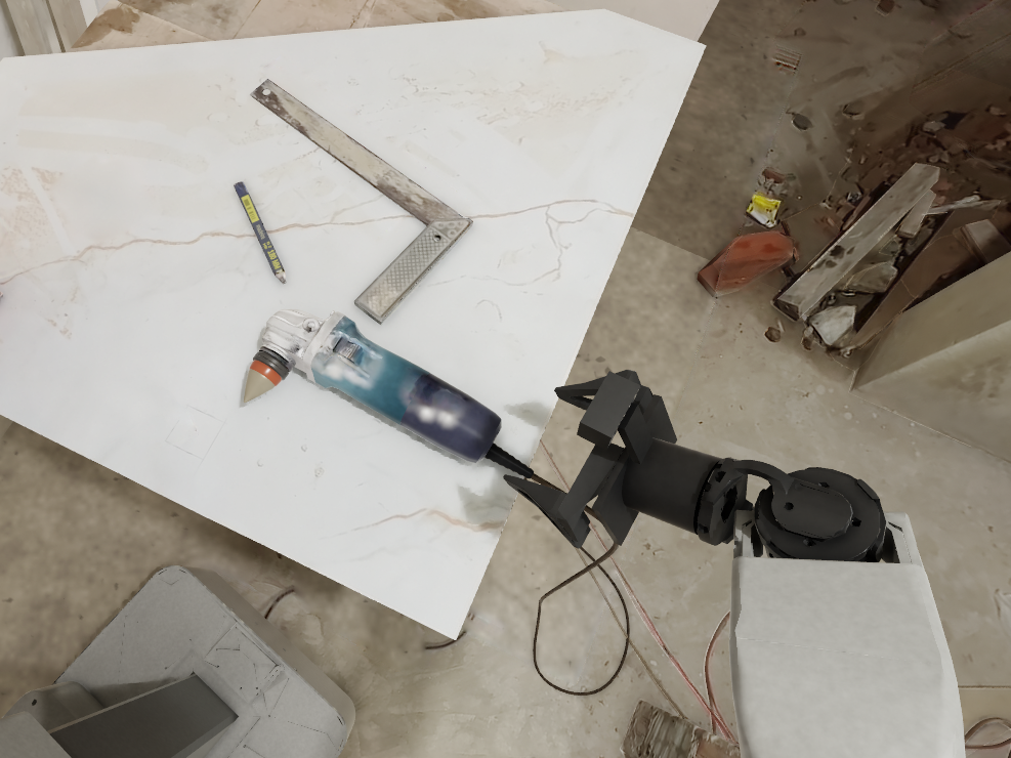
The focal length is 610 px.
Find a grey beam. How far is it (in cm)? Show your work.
Position in the image: (858, 233)
Opposite edges: (784, 313), (934, 166)
Size in pixels = sqrt((934 - 784)^2 + (313 - 166)^2) = 210 px
True size: about 53.6 cm
Distance = focal length * true size / size in pixels = 610 * 53.6 / 210 = 155.7 cm
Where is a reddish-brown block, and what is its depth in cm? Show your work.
Position in the image: (742, 265)
Opposite edges: (701, 284), (786, 234)
Size in pixels = sqrt((786 - 701)^2 + (284 - 234)^2) = 99 px
True size: about 26.4 cm
Distance = focal length * true size / size in pixels = 610 * 26.4 / 99 = 162.7 cm
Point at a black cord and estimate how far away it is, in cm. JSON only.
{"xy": [614, 546], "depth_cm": 67.9}
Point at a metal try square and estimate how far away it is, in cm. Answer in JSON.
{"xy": [452, 227], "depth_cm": 72.5}
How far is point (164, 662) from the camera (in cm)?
117.0
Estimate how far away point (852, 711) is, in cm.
27.5
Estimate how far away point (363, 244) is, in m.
0.728
